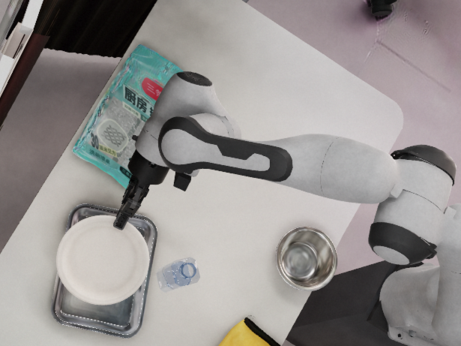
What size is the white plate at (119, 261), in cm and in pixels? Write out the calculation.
Actual size ~ 18.1 cm
Edges: (56, 260), (148, 260)
Size in the image = 148 - 56 = 92 px
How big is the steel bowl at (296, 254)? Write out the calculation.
Actual size ~ 13.6 cm
Edges: (306, 226), (306, 291)
Size in the image = 291 - 226 = 65 px
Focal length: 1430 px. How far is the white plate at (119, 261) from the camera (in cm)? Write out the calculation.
Depth = focal length * actual size / size in the image = 1430 * 18.1 / 92 = 281.3 cm
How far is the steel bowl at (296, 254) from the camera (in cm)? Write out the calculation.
Depth = focal length * actual size / size in the image = 1430 * 13.6 / 65 = 299.2 cm
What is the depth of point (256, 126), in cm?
306.2
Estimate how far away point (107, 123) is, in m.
2.966
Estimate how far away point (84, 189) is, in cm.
295.7
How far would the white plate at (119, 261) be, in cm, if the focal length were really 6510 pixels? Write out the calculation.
Depth = focal length * actual size / size in the image = 6510 * 18.1 / 92 = 1280.8 cm
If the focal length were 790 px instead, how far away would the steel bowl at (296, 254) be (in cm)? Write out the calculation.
Depth = focal length * actual size / size in the image = 790 * 13.6 / 65 = 165.3 cm
